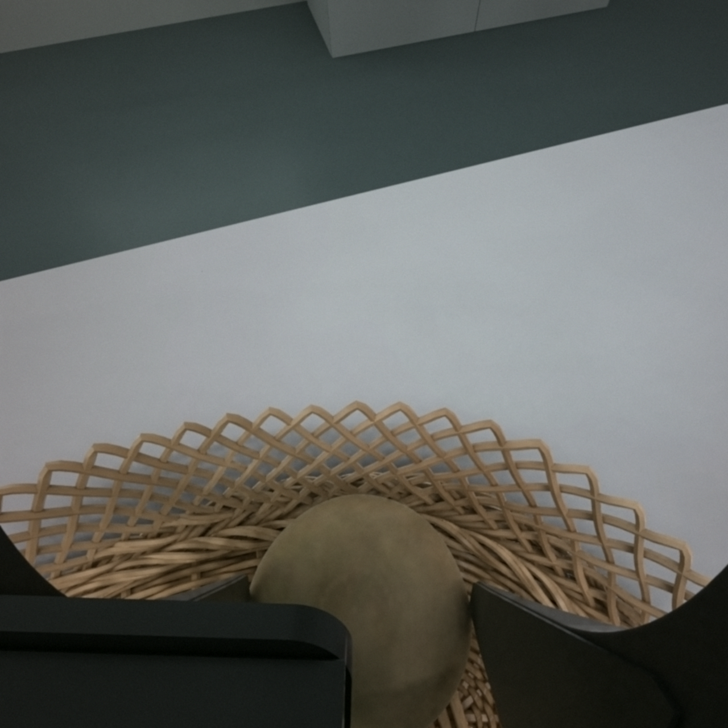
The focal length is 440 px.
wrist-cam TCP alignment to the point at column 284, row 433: left by 28 mm, up by 42 mm
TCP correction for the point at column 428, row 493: right by 28 mm, up by 5 mm
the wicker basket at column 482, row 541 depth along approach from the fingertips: 32 mm
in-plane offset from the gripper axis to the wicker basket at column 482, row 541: right by 50 mm, down by 10 mm
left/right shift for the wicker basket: right by 50 mm
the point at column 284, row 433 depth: 158 mm
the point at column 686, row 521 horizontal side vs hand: right
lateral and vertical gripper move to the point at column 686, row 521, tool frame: right by 145 mm, down by 15 mm
